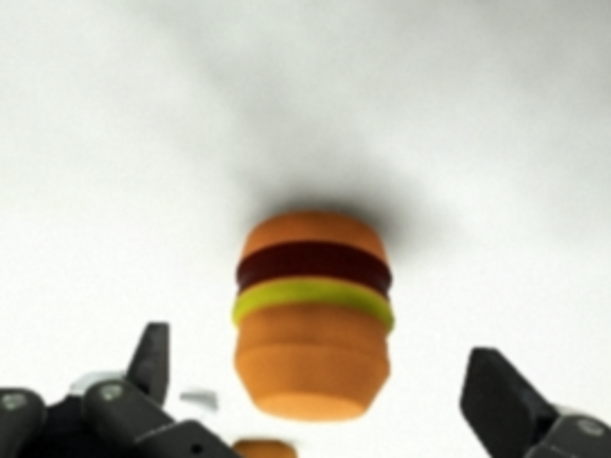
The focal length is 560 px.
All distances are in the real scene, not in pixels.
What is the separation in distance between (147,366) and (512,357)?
22.1cm

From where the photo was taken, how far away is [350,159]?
162 millimetres

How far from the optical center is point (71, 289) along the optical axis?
0.799ft

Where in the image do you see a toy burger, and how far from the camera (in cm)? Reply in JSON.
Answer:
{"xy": [285, 274], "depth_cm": 16.9}

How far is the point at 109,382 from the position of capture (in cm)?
11.3

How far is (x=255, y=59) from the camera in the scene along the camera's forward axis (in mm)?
131

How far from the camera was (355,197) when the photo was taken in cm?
17.8

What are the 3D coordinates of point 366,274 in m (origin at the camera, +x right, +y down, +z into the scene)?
(0.017, 0.014, 0.175)

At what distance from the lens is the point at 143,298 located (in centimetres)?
24.9

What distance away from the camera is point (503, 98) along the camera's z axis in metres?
0.142

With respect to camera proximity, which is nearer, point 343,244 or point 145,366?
point 145,366

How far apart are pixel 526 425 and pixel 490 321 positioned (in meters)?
0.126

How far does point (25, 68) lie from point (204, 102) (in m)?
0.045

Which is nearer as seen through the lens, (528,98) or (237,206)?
(528,98)

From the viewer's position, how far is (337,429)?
0.463 metres

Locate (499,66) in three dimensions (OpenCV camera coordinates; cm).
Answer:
(4.2, -3.6, 13.4)

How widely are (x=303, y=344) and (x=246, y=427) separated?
0.354m
